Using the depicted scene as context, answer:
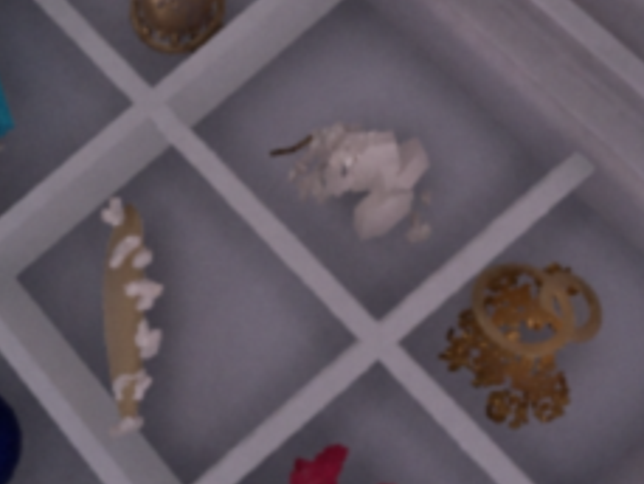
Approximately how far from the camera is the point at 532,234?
0.110 m

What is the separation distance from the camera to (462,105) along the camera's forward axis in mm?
114

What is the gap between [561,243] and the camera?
0.360 ft

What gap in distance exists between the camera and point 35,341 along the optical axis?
10.4 centimetres

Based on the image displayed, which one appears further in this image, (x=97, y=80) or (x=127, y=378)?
(x=97, y=80)

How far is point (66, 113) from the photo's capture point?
12.0 cm

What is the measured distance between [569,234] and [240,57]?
0.222ft

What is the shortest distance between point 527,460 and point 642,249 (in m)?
0.042

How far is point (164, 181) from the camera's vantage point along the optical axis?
0.117 m

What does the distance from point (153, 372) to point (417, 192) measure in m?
0.059

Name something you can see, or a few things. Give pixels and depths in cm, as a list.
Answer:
- gold earring (175, 18): 11.2 cm

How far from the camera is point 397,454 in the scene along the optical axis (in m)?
0.108

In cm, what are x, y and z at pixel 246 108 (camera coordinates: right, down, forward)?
(-1.5, -2.6, 11.7)

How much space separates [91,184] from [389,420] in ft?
0.223

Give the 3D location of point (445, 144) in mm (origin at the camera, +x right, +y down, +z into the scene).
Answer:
(23, -18, 113)

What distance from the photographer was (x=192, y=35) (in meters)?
0.116
